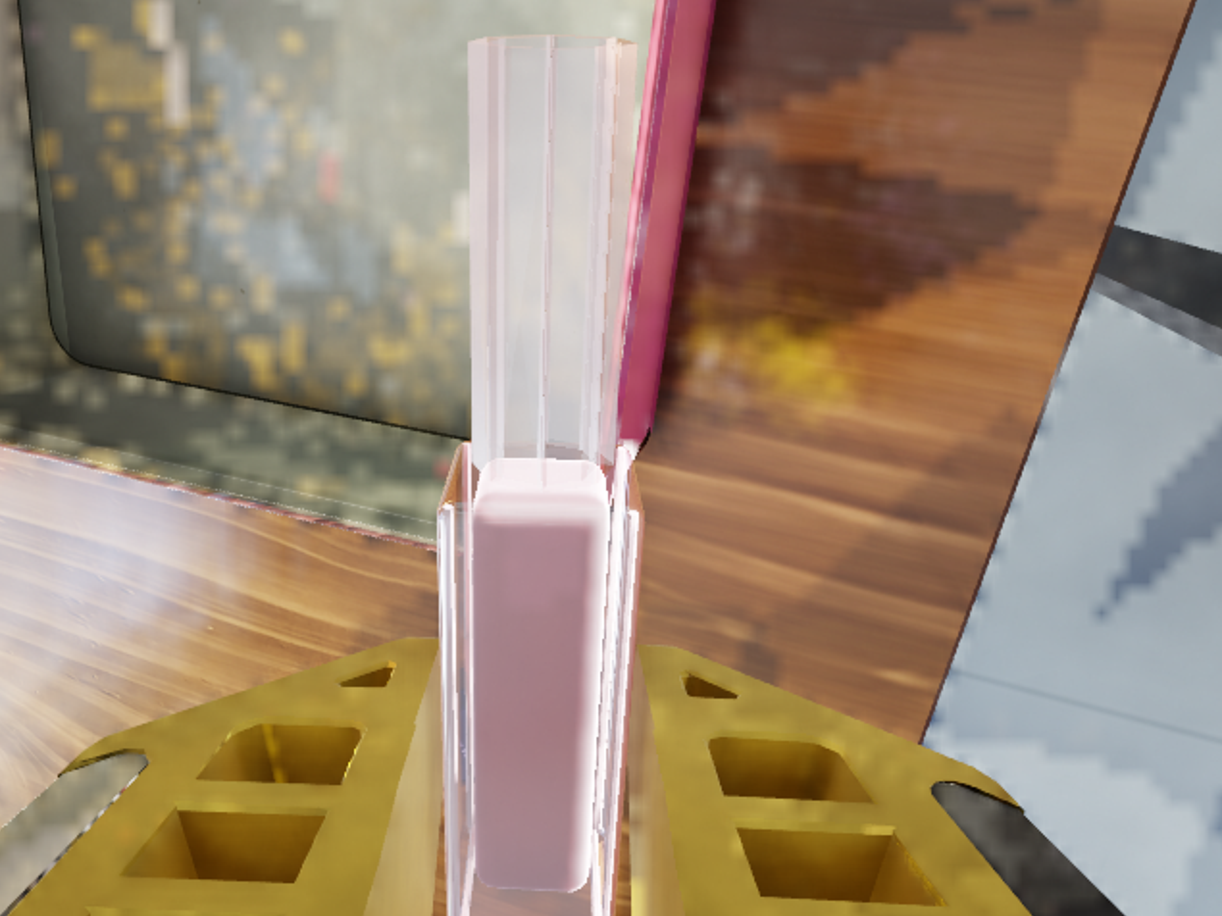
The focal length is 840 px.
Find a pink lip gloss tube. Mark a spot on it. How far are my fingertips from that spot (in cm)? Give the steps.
Where the fingertips would meet: pixel (539, 668), depth ≈ 9.4 cm
Pink lip gloss tube: pixel (535, 108), depth ≈ 6.2 cm
Ahead = object depth − fingertip depth = 6.2 − 9.4 = -3.2 cm
Right of the fingertips ≈ -0.1 cm
Down from the fingertips ≈ -4.9 cm
Distance = √(ahead² + right² + down²) = √((-3.2)² + (-0.1)² + (-4.9)²) = 5.9 cm
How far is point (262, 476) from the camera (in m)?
0.191
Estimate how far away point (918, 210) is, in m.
0.173
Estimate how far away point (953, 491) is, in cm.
18.9
